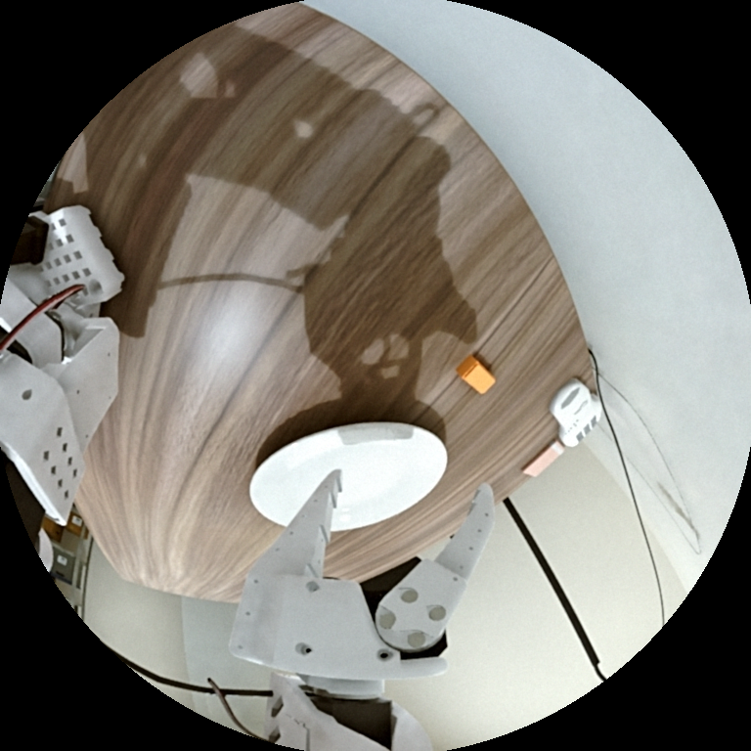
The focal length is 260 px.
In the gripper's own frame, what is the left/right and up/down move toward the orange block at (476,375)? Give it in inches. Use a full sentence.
Along its own axes, the gripper should go toward the orange block at (476,375) by 2.9 inches to the right and 1.0 inches up.

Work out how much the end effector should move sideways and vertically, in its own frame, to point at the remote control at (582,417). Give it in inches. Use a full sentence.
To center the remote control at (582,417) on the tool axis, the gripper moves 11.4 inches to the right and 3.0 inches down.

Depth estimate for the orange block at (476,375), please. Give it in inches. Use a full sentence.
The orange block at (476,375) lies at roughly 7.0 inches from the camera.

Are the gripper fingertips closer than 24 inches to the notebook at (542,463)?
Yep.

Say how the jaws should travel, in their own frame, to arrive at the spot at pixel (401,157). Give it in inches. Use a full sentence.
The fingertips will meet the spot at pixel (401,157) after a gripper-frame move of 0.5 inches to the right, 6.1 inches up and 1.4 inches forward.

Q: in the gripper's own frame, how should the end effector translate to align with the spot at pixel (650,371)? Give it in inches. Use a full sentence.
You point straight at the spot at pixel (650,371) after moving 9.7 inches to the right and 1.8 inches up.

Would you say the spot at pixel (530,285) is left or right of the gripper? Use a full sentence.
The side of the gripper that the spot at pixel (530,285) is on is the right.

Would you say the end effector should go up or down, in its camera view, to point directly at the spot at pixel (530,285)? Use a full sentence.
To point straight at the spot at pixel (530,285), the robot's hand shifts in its camera picture up.

